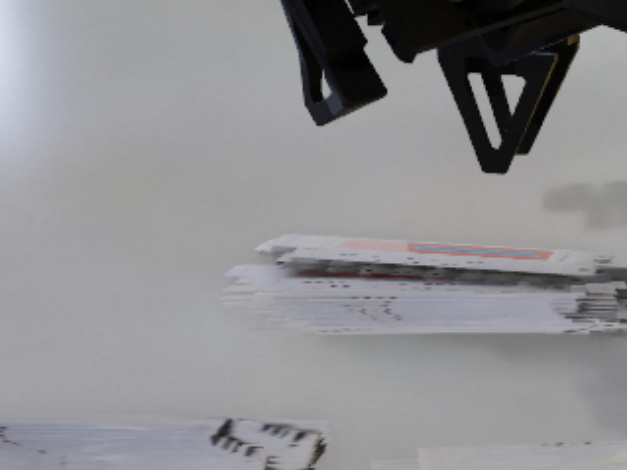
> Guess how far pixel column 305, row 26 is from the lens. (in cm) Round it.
67 cm
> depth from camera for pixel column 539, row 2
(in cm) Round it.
67 cm
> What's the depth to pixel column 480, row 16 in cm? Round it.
66 cm
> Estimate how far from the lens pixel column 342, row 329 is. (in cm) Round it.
93 cm
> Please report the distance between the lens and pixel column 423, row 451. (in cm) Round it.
80 cm
